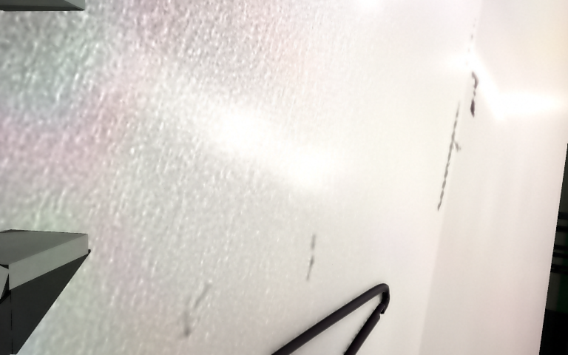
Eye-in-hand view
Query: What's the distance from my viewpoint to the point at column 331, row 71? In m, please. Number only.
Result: 0.562
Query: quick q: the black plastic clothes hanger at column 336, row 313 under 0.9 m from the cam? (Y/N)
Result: Y
